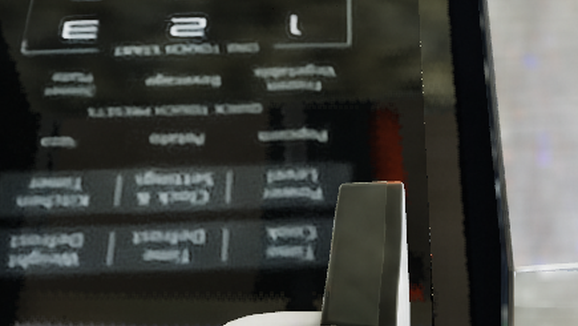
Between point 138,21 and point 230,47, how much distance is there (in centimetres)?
1.9

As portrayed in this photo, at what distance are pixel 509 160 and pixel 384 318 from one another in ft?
0.213

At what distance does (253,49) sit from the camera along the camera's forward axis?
0.859 feet

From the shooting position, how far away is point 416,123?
24.6 centimetres

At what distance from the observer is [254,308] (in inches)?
8.79

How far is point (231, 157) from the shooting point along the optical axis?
0.245 metres

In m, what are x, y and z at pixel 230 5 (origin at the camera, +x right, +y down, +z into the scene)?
(-0.011, -0.029, 0.270)

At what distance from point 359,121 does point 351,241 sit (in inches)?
4.15

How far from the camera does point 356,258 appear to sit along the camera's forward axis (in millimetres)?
140

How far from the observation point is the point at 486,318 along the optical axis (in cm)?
21.7

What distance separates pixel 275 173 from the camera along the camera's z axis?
0.241 m

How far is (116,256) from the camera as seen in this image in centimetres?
23.2

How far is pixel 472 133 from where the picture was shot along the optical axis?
0.243m

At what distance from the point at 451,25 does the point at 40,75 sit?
0.075 meters

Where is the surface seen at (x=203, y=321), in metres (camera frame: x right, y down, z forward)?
(-0.013, 0.025, 0.222)

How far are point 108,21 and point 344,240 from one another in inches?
5.31

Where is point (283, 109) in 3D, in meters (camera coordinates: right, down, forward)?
(-0.001, -0.009, 0.251)
